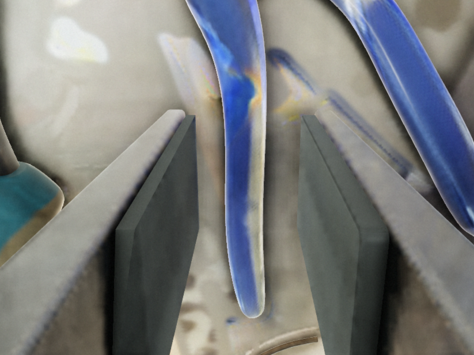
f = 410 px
| gripper line-up move for the thin brown offcut at (x=285, y=344) | 0.4 inches to the right / 2.6 inches down |
| point (x=442, y=153) vs point (x=262, y=191) gripper proximity | Point (x=262, y=191) |
| the blue-handled cutters at (x=235, y=30) in-plane end effector correction | 0.1 inches to the left / 1.3 inches up |
